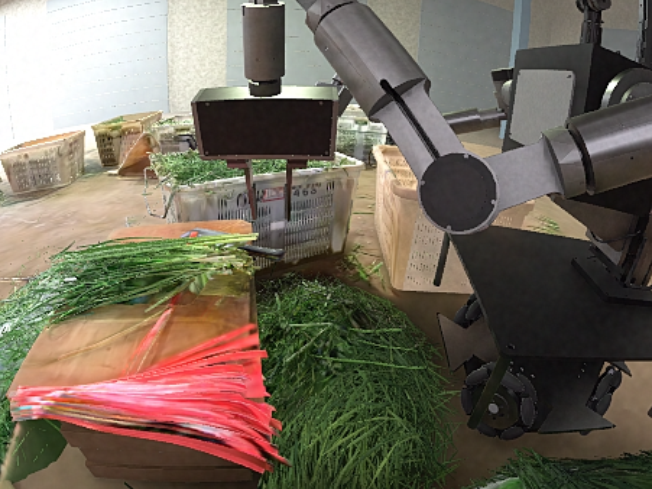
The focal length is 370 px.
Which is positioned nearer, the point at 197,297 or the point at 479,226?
the point at 479,226

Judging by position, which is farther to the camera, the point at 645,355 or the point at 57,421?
the point at 57,421

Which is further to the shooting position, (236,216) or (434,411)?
(236,216)

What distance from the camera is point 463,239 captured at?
0.781 metres

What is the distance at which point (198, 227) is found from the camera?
2.775 feet

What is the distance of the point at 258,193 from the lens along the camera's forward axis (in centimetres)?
107.6

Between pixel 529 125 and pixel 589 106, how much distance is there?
0.172 m

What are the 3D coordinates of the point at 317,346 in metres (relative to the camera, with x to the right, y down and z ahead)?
(-0.018, 0.216, 0.755)

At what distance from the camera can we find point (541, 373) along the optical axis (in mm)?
646

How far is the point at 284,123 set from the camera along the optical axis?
0.386 meters

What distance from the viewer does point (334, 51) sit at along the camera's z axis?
0.267 m

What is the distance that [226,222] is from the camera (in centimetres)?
88.2

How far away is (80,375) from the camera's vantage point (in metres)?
0.399

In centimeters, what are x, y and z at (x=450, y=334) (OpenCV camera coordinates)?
(27.8, 19.7, 76.2)

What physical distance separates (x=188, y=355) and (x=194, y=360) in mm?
23

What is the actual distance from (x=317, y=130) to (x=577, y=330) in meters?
0.508

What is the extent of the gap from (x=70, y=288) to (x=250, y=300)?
34.3cm
